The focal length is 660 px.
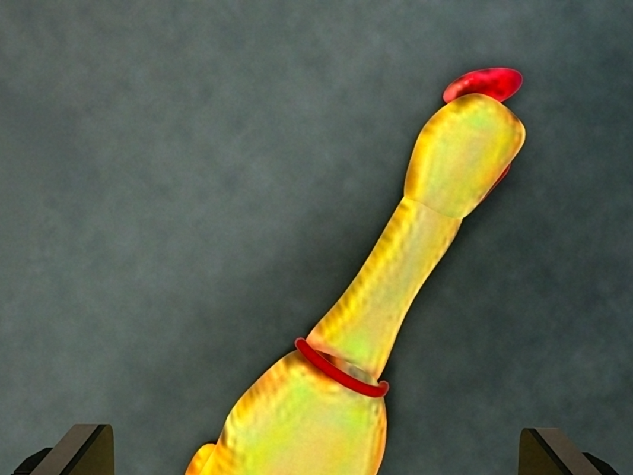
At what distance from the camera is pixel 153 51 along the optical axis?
311 mm

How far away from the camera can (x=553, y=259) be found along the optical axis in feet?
1.065

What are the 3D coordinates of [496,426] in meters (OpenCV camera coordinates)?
(0.090, 0.095, 0.334)

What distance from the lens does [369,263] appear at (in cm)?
30.1

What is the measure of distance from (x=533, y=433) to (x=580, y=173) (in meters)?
0.217

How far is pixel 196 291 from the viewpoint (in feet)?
1.063

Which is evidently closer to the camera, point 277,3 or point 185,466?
point 277,3

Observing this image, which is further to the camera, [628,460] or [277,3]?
[628,460]

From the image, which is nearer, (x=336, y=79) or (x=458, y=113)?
(x=458, y=113)

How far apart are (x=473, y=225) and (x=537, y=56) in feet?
0.276

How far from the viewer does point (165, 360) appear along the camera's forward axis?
327 millimetres

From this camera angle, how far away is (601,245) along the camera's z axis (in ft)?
1.064

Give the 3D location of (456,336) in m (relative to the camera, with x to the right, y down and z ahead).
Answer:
(0.069, 0.049, 0.328)

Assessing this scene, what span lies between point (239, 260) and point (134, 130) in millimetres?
79

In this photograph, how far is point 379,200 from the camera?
0.320 metres

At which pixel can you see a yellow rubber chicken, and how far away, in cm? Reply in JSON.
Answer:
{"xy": [280, 415], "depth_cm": 27.9}

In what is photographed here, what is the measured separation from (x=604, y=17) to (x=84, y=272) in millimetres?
275

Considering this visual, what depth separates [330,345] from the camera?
0.296 m
